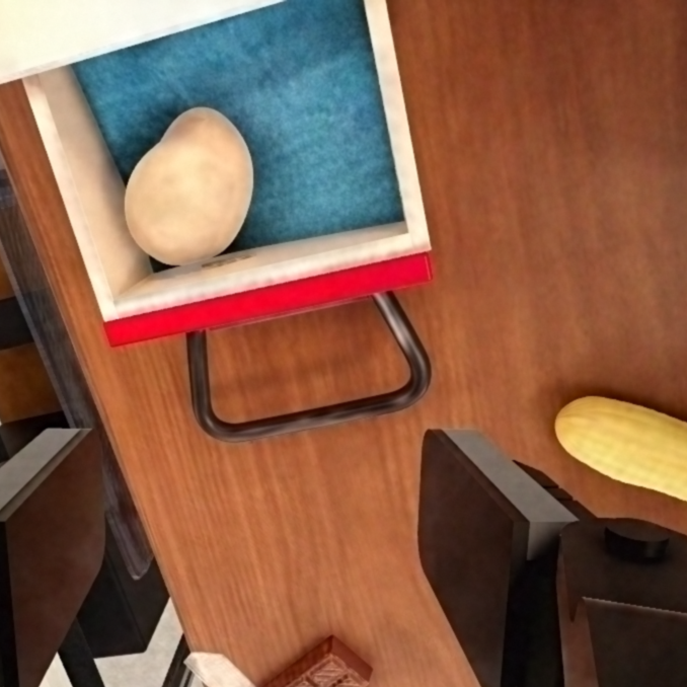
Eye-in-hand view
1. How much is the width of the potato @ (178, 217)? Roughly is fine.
approx. 2 in
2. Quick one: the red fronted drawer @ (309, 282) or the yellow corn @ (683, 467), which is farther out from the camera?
the yellow corn
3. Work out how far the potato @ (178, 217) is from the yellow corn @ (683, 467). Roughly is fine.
approx. 9 in
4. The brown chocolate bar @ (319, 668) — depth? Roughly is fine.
approx. 15 in
